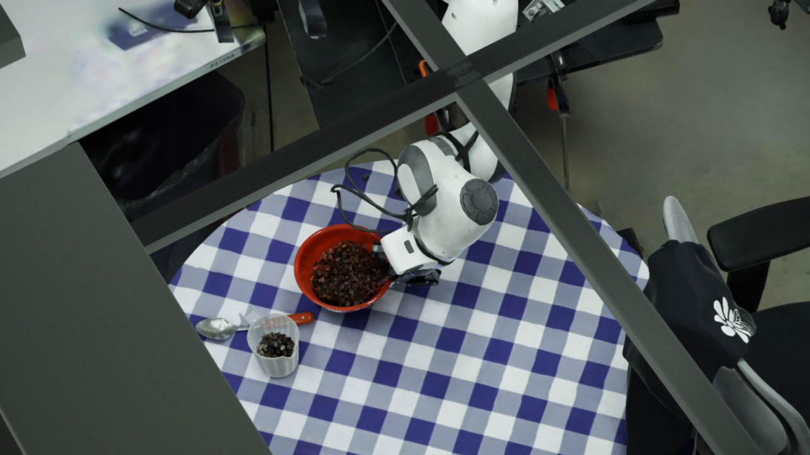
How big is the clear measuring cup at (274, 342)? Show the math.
Real span ≈ 10.7 cm
Edges: (266, 314), (285, 375)
Span in pixels = √((285 - 266)² + (375 - 314)²) = 64 px
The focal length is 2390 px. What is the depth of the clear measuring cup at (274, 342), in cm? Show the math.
Distance from the camera = focal length · real span / span in pixels = 2390 · 10.7 / 64 = 399.6 cm
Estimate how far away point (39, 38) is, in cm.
424.4
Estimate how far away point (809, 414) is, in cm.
407.2
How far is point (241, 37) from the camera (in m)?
4.230
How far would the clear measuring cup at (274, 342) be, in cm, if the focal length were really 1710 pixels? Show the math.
Distance from the camera = focal length · real span / span in pixels = 1710 · 10.7 / 64 = 285.9 cm
